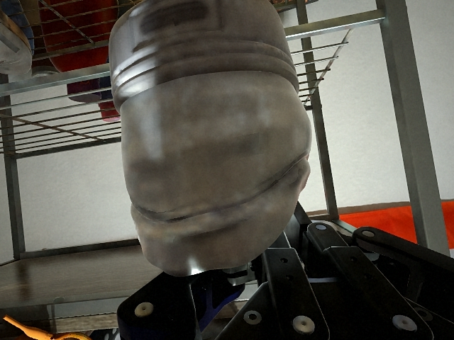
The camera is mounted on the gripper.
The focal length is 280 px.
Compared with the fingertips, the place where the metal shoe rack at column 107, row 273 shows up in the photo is lower.
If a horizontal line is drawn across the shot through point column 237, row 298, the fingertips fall above it.
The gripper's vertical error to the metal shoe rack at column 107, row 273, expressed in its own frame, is 15 centimeters down.
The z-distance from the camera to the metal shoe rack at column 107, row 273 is 35 centimeters.
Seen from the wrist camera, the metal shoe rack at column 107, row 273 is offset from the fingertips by 18 centimeters left.
